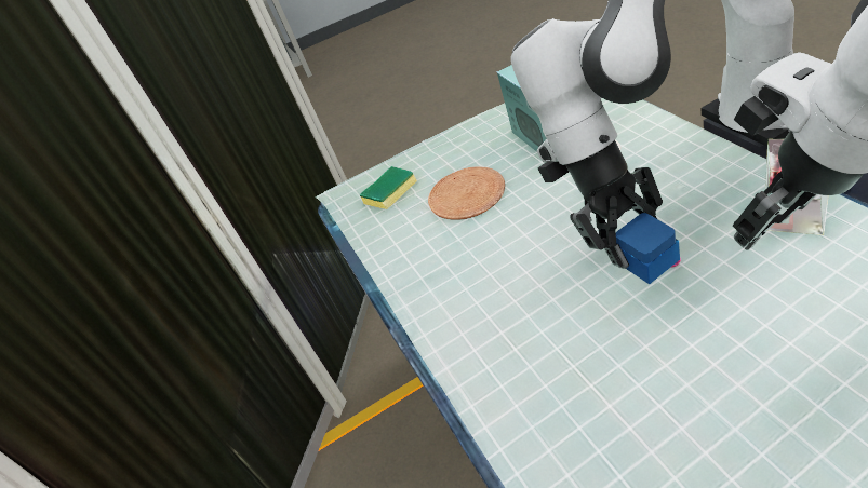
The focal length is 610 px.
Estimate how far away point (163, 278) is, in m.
1.19
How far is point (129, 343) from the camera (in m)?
1.10
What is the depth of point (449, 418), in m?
0.83
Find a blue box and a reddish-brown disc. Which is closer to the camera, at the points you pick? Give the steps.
Blue box: at (659, 249), depth: about 81.2 cm
Reddish-brown disc: at (452, 201), depth: about 119.5 cm
Compare the depths: 81.2 < 119.5
Closer: blue box
